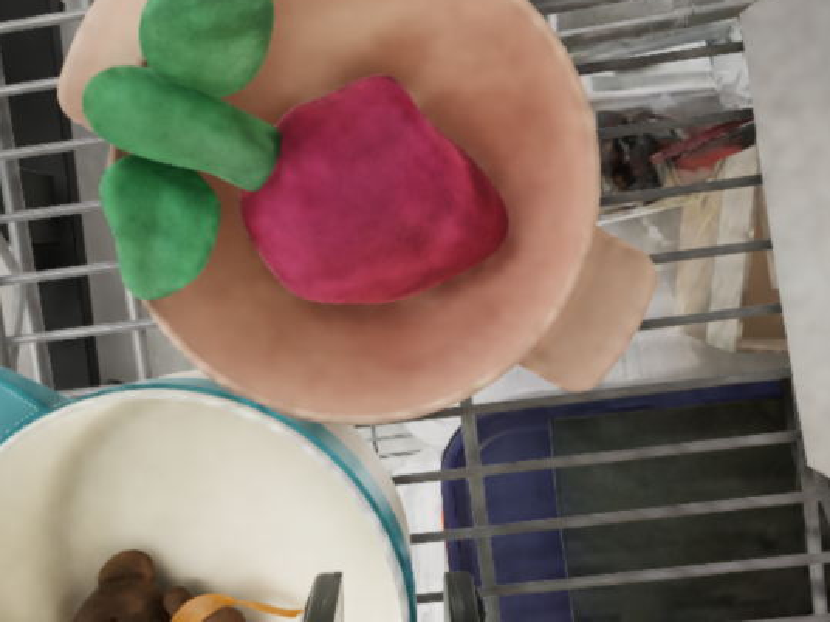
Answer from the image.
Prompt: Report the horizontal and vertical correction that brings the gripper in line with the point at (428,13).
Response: Right: 1.0 centimetres, up: 16.2 centimetres.

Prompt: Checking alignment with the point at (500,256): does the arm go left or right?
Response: Right.

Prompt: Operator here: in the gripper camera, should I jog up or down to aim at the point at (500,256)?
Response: Up.

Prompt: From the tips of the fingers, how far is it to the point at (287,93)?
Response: 15.2 centimetres.

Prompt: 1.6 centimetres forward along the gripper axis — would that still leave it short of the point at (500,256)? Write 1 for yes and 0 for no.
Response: 1

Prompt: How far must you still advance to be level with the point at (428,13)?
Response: 1.6 centimetres.

